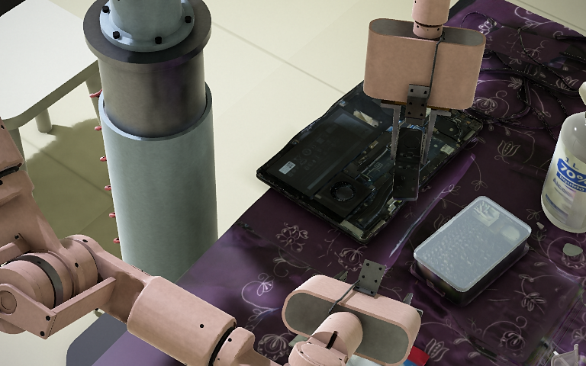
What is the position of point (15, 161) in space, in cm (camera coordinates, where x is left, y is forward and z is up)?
(27.7, 102.5, 2.2)

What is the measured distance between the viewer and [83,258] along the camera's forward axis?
41.25 inches

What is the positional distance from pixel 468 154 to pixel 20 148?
1.032 metres

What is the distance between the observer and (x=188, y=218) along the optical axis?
1.702m

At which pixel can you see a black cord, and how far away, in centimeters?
(571, 92), 171.9 centimeters

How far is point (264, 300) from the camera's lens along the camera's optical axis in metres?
1.433

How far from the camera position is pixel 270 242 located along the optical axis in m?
1.502

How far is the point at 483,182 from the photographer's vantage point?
1.594 meters

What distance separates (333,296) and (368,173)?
0.440 m

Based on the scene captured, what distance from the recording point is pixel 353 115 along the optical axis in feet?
5.446

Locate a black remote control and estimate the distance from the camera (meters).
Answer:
(412, 148), 1.448 meters

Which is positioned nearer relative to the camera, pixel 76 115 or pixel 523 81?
pixel 523 81

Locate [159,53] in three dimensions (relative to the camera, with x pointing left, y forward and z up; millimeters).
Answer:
(188, 1441, 181)

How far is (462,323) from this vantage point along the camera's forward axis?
141.5 centimetres

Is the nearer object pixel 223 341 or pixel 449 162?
pixel 223 341

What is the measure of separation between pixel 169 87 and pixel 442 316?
1.668ft

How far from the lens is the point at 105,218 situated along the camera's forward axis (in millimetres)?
2500

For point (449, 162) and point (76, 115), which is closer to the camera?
point (449, 162)

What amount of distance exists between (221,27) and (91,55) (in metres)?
0.829
